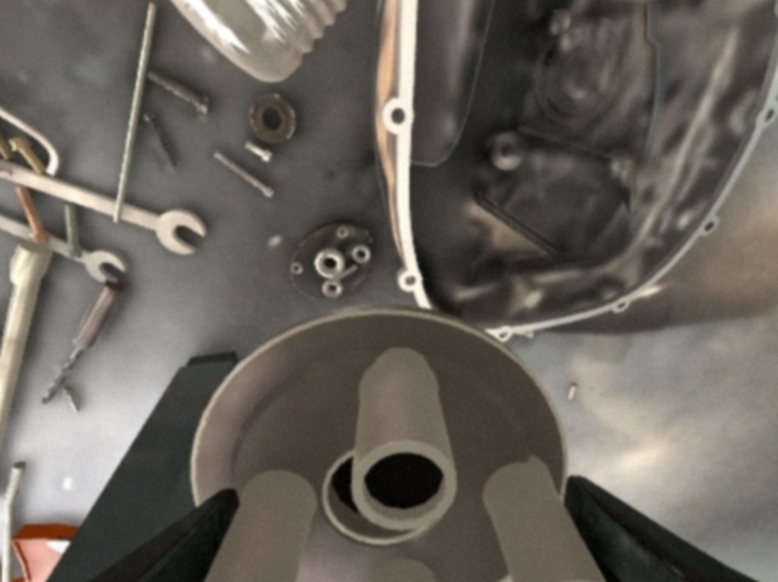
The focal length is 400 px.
How big a vertical shift, in the end effector's frame, aims the gripper at the loose bolt at (208, 104)? Use millimeters. Use signs: + is down. -111
How far do I shift left or right to line up with the loose bolt at (208, 104)? Use millimeters. Count left as positive. 117
What left-right and up-down translation of the end effector aligns it with the wrench at (48, 184), leaving depth alone? Use millimeters. Count left and down as positive. [228, -64]
From the fingertips, how far forward (along the gripper axis) is the loose bolt at (208, 104)? Use millimeters. 213
